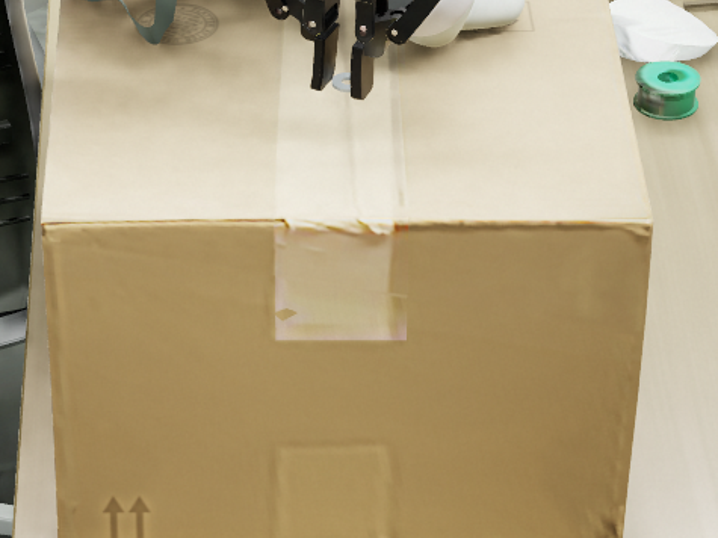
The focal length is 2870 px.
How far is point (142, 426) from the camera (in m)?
1.735
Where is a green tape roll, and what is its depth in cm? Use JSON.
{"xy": [674, 97], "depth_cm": 219.7}
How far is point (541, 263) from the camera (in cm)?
166.1
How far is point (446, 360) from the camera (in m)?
1.702
